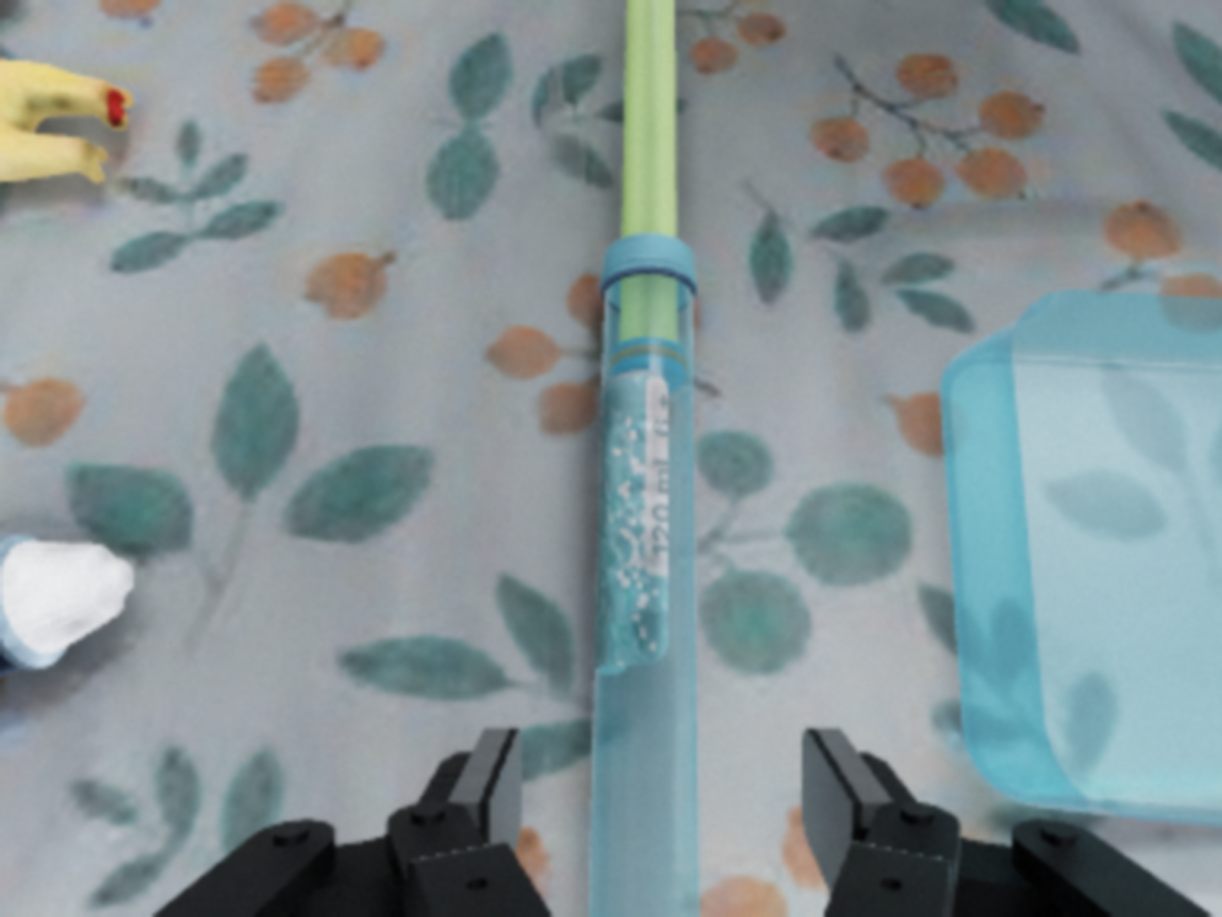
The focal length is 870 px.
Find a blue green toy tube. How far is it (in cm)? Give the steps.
Position in the image: (660, 539)
Edges: (598, 458), (692, 458)
Span in the image = 692 − 598 = 94 px
Physical span ≈ 2.6 cm
Depth = focal length × physical span ÷ span in the image = 870 × 2.6 ÷ 94 = 24.1 cm
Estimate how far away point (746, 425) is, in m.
0.271
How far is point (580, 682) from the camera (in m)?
0.244
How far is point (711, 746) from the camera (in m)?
0.239
